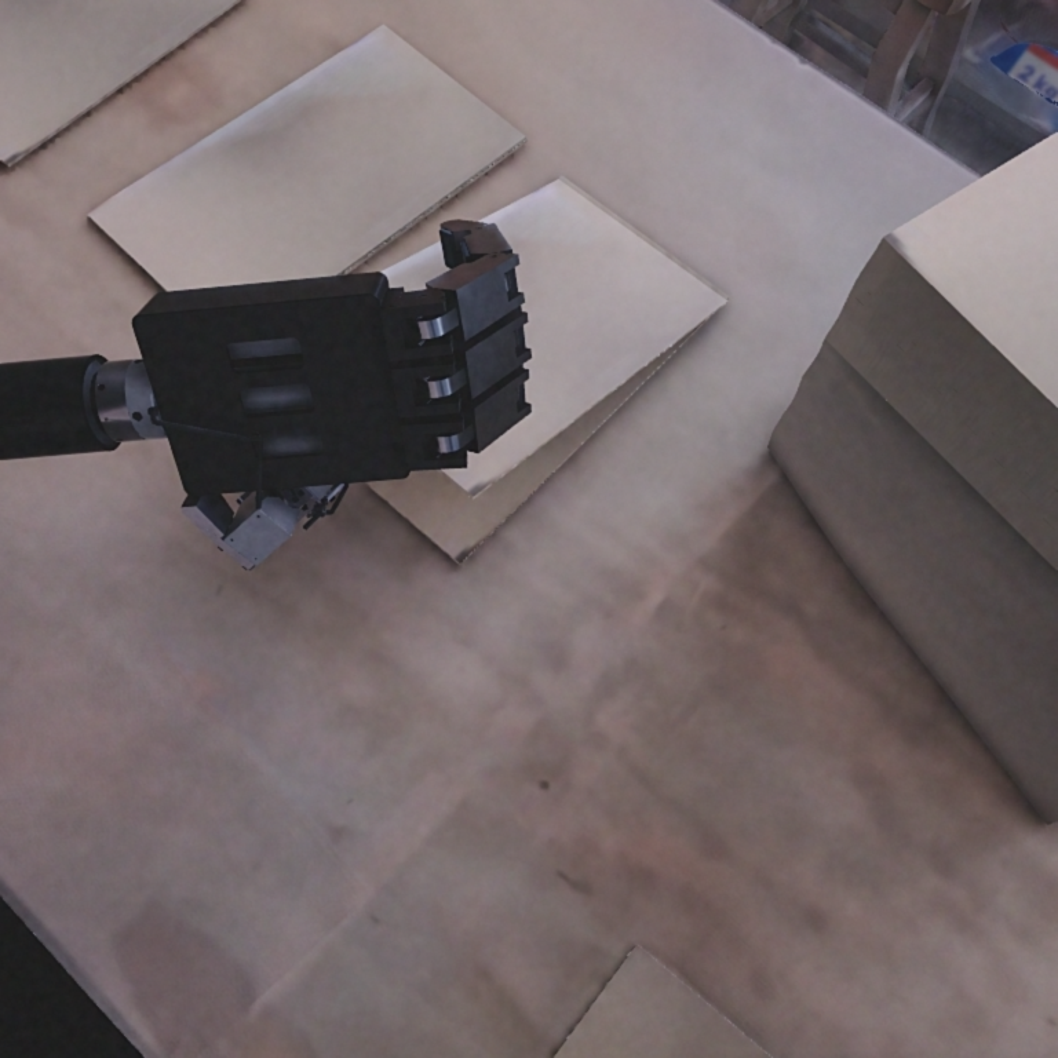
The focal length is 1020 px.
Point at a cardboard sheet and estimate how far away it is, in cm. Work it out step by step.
Pixel: (276, 197)
Edge pixels: (154, 280), (461, 86)
Span in pixels = √((461 − 154)² + (280 − 86)²) = 363 px
True span ≈ 31.1 cm
Depth = focal length × true span / span in pixels = 1020 × 31.1 / 363 = 87.4 cm
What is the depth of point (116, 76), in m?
0.849
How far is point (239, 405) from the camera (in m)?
0.513
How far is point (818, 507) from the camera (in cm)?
72.8
